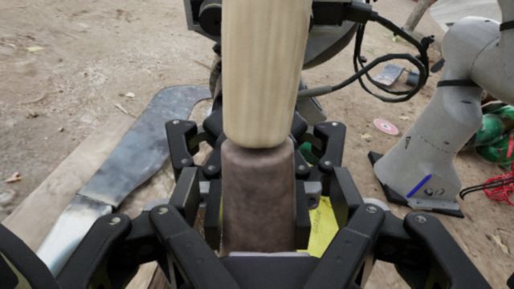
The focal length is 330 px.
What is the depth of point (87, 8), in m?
1.04
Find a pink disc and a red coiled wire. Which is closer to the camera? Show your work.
Pink disc: pixel (377, 122), depth ≈ 106.7 cm
Red coiled wire: pixel (499, 190), depth ≈ 88.6 cm
Compare the depths: 88.6 < 106.7
Closer: red coiled wire
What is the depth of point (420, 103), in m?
1.33
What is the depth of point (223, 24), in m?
0.14
